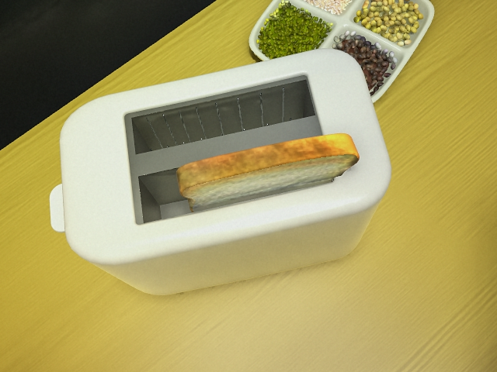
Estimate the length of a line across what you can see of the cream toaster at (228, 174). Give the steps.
Actual span ≈ 24.6 cm
Edge pixels: (50, 214), (384, 141)
Apparent span = √((384 - 50)² + (214 - 141)²) = 342 px
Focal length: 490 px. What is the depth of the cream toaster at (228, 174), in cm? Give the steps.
Distance from the camera = focal length · actual span / apparent span = 490 · 24.6 / 342 = 35.2 cm
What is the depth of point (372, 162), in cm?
32.3
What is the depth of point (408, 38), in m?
0.528
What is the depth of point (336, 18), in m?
0.536
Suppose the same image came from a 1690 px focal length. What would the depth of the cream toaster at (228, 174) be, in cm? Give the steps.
Distance from the camera = focal length · actual span / apparent span = 1690 · 24.6 / 342 = 121.6 cm
